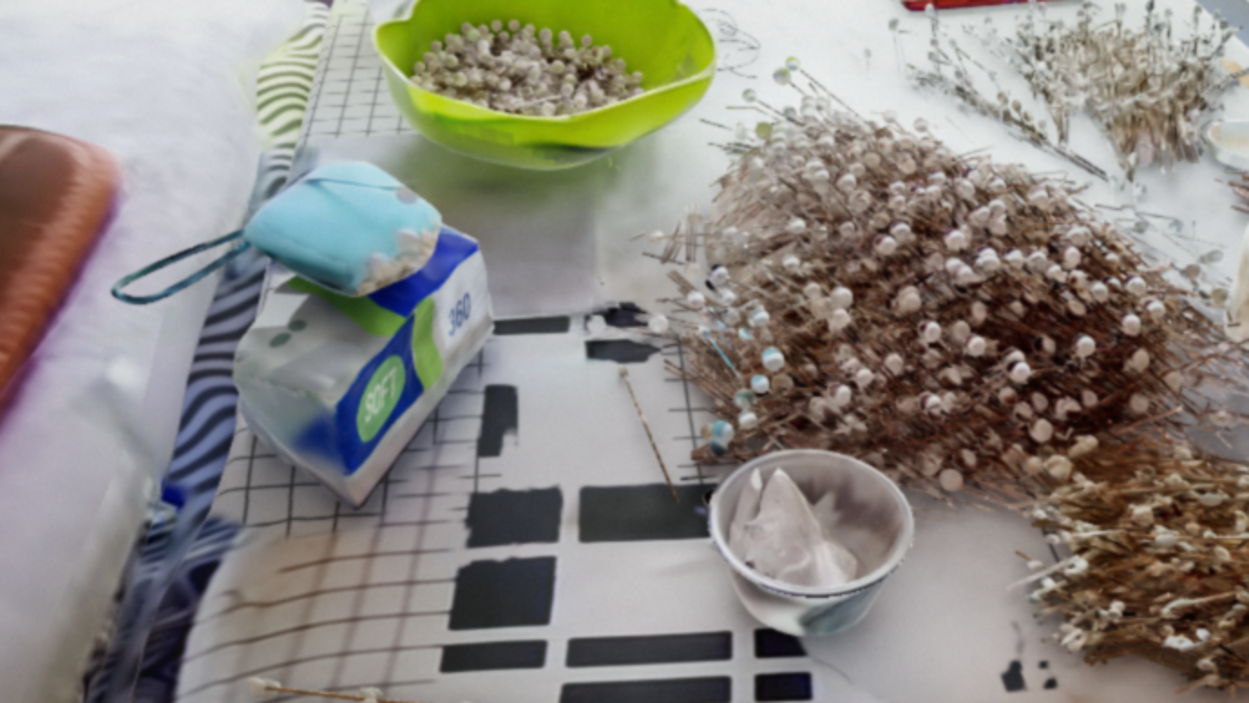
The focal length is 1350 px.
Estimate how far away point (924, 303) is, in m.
0.662
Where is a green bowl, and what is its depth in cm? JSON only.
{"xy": [639, 2], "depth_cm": 99.5}
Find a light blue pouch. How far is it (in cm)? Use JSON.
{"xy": [317, 241], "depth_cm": 63.2}
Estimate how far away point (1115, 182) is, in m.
0.856
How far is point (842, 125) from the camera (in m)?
0.745
